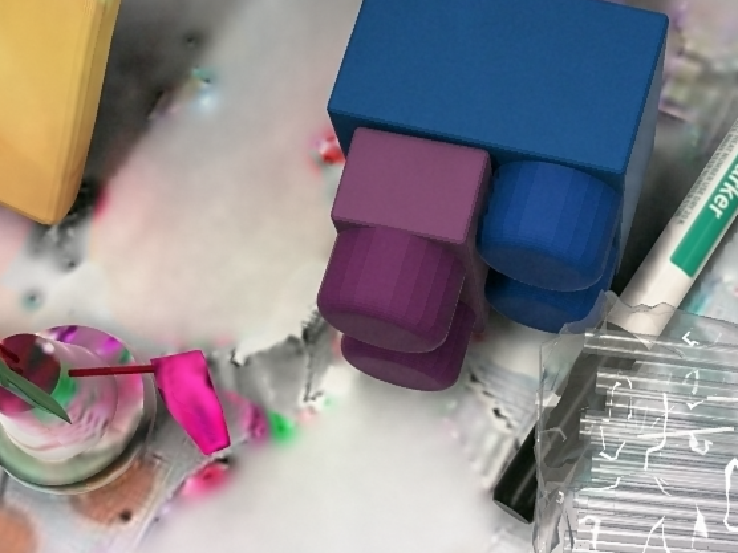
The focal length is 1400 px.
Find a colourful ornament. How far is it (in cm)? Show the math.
Location: (72, 382)
Opposite edges: (58, 494), (110, 334)
Span in the image = √((110 - 58)² + (494 - 334)²) = 168 px
Actual span ≈ 3.9 cm
Depth = focal length × actual span / span in the image = 1400 × 3.9 / 168 = 32.5 cm
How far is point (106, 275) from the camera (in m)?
0.352
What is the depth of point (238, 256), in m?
0.352
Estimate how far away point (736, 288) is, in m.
0.341
